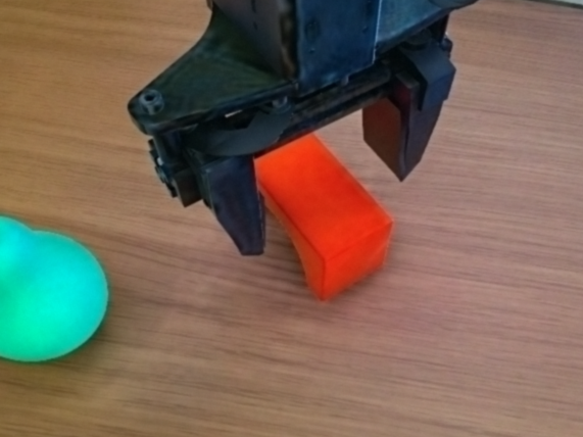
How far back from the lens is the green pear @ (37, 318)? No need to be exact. Estimated at 7in.
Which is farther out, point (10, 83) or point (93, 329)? Point (10, 83), by depth.
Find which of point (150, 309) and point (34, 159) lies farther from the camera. Point (34, 159) is the farther one.
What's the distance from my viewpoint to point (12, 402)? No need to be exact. Approximately 7in.
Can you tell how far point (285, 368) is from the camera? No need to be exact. Its depth is about 7in.
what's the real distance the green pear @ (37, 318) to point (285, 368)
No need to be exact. Looks like 3in.
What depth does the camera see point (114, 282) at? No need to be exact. Close to 8in.
